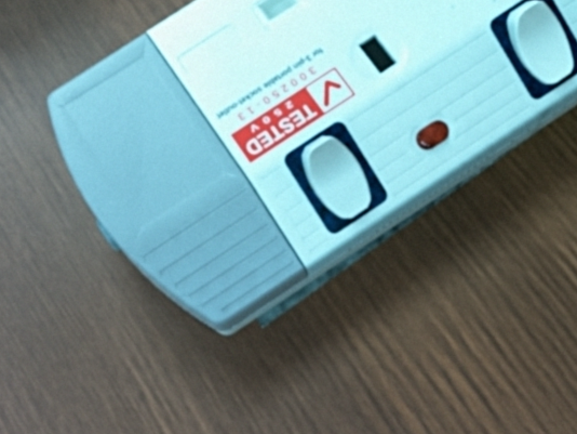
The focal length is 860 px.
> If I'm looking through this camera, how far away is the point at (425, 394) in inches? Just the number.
7.7
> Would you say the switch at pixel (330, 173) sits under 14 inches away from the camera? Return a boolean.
True
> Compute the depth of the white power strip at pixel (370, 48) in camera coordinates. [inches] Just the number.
7.6
